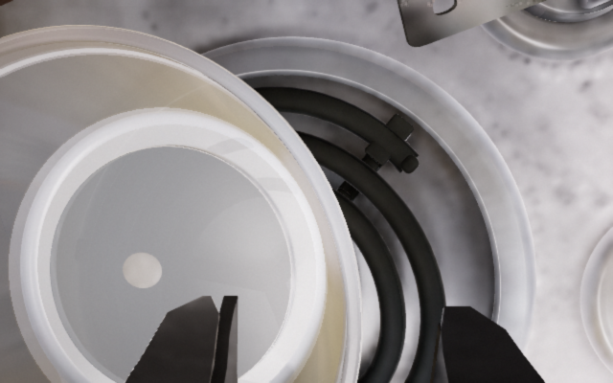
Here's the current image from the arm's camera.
- depth of the spot at x=537, y=77
[A] 8.7 cm
[B] 17.3 cm
- [B]
- What is the depth value of the spot at x=375, y=189?
[A] 3.8 cm
[B] 7.9 cm
[C] 16.2 cm
[D] 1.9 cm
- [C]
- From where this photo was taken, how far away is the spot at x=431, y=261?
[A] 25.5 cm
[B] 16.2 cm
- [B]
- i need the depth for the spot at x=339, y=199
[A] 16.5 cm
[B] 35.2 cm
[C] 75.4 cm
- [A]
- Q: distance between the spot at x=392, y=6 and the spot at x=537, y=77?
[A] 4.4 cm
[B] 2.3 cm
- [A]
